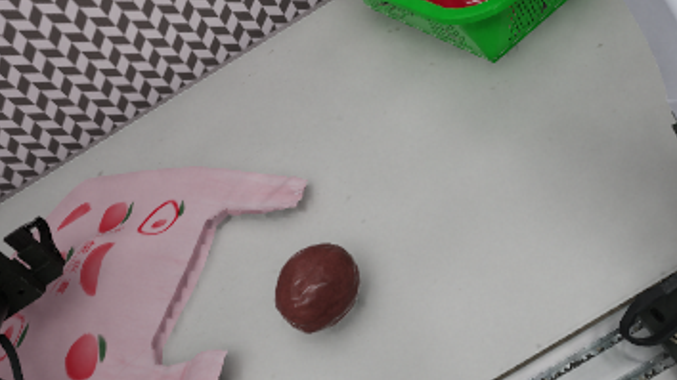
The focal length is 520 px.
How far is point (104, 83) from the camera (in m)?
0.937
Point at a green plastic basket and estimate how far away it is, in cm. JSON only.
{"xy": [480, 27], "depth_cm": 59.6}
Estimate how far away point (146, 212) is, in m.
0.692
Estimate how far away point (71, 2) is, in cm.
85.0
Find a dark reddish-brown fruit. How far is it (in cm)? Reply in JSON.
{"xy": [303, 289], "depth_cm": 45.2}
